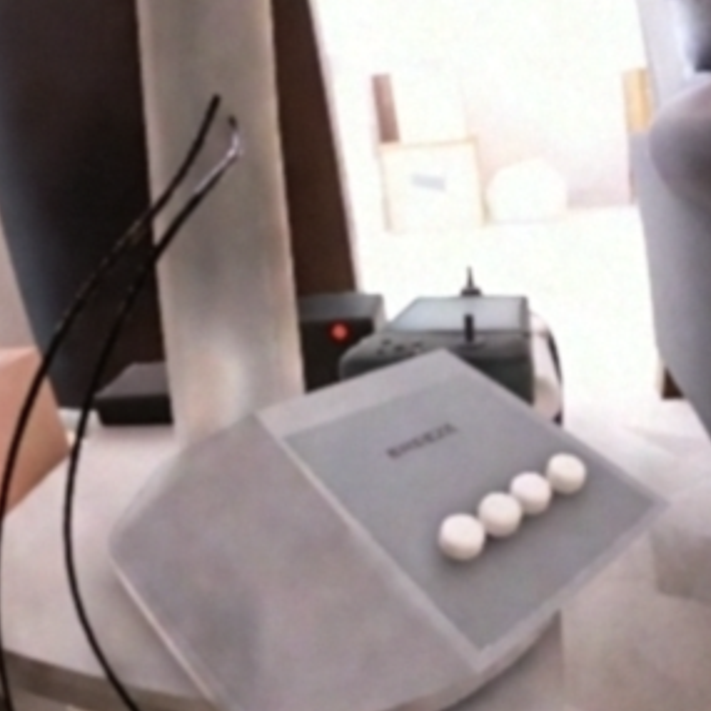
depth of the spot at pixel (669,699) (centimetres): 47.9
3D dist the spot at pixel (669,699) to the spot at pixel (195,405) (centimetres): 53.8
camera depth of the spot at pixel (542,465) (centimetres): 23.7
